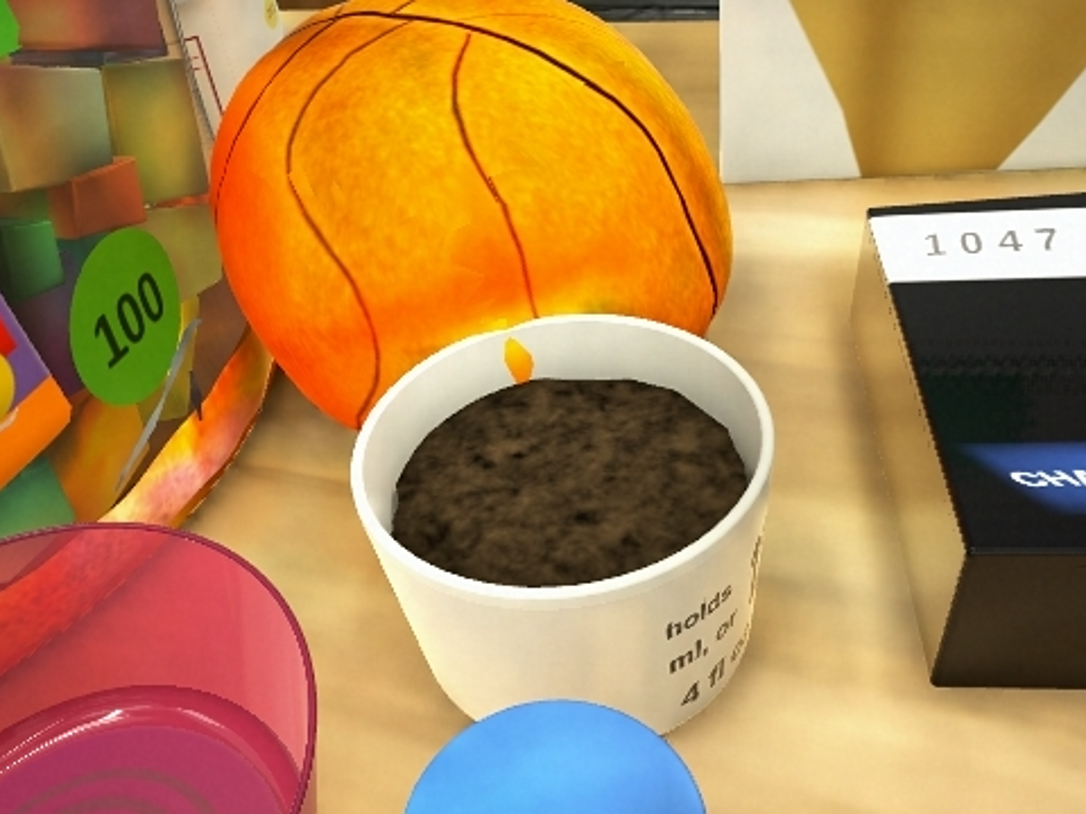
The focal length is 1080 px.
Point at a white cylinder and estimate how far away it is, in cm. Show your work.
Position in the image: (650, 620)
Endpoints: (355, 503), (764, 534)
Size in pixels = √((764 - 355)² + (534 - 503)²) = 410 px
Physical size ≈ 7.6 cm
Distance = focal length · physical size / size in pixels = 1080 · 7.6 / 410 = 20.0 cm
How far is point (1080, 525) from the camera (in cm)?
19.2
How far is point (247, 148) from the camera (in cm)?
26.0
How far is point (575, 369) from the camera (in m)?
0.250
